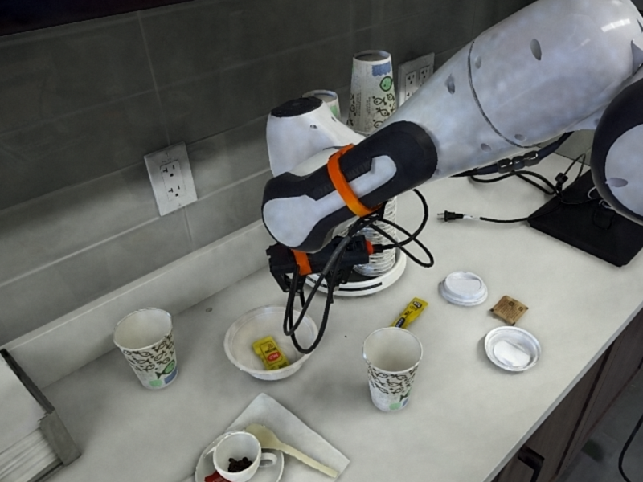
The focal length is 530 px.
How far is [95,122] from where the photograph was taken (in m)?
0.78

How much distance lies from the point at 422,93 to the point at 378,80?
0.37 meters

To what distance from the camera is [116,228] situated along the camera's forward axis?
0.87 m

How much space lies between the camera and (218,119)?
909 millimetres

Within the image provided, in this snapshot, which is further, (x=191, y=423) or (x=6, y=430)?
(x=191, y=423)

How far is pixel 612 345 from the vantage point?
111.9 centimetres

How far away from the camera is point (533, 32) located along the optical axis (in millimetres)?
388

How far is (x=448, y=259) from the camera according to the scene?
111.2cm

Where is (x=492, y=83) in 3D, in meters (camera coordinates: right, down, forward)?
(0.136, -0.125, 0.417)

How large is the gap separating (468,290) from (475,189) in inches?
15.98

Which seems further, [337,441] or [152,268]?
[152,268]

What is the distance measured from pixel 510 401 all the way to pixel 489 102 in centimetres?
56.8

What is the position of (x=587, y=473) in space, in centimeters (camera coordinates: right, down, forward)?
(82.4, 72.0, 159.7)

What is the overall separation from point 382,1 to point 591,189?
2.169 ft

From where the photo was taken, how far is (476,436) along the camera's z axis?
2.562 ft

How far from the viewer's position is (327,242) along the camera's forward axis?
0.62m

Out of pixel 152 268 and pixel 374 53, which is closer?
pixel 374 53

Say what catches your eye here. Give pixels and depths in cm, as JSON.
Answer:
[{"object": "white cup lid", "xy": [459, 294], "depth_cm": 99.6}, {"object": "napkin holder", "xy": [64, 450], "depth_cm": 76.7}, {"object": "pale utensil", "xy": [274, 443], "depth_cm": 76.6}, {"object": "yellow packet", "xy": [413, 305], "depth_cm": 99.7}, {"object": "white espresso cup", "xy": [224, 451], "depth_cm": 74.8}]
